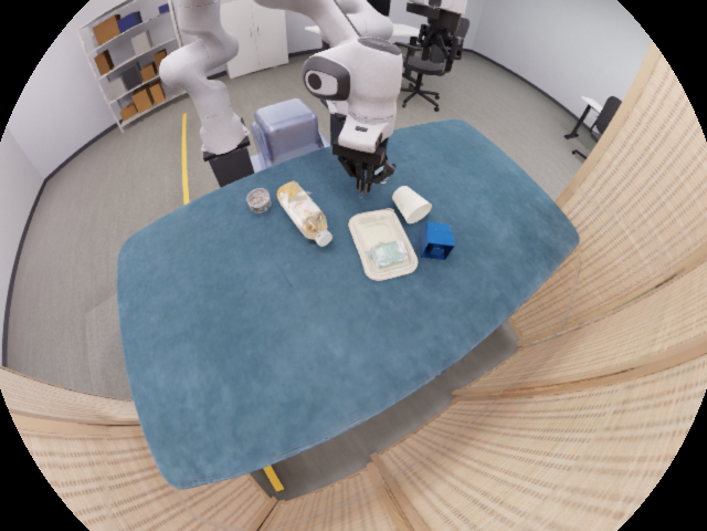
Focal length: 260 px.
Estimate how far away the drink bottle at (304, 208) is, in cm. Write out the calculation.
Actual size ≈ 6.2 cm
Opposite edges: (291, 218), (313, 202)
Size in the image = √((313 - 291)² + (218 - 202)²) = 27 px
Distance from the camera = focal length · actual size / size in the image = 260 · 6.2 / 27 = 59.7 cm
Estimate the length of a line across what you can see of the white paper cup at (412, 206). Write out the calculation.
Actual size ≈ 9.7 cm
Opposite edges: (396, 190), (423, 217)
Size in the image = √((423 - 396)² + (217 - 190)²) = 38 px
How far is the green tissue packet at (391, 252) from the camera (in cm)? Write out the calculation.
Actual size ≈ 7.7 cm
Opposite edges: (372, 258), (405, 249)
Size in the image = √((405 - 372)² + (258 - 249)²) = 34 px
Distance from the camera = focal length · actual size / size in the image = 260 · 7.7 / 34 = 58.9 cm
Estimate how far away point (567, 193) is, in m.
0.686
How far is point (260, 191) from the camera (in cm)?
62.8
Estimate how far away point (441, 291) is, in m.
0.544
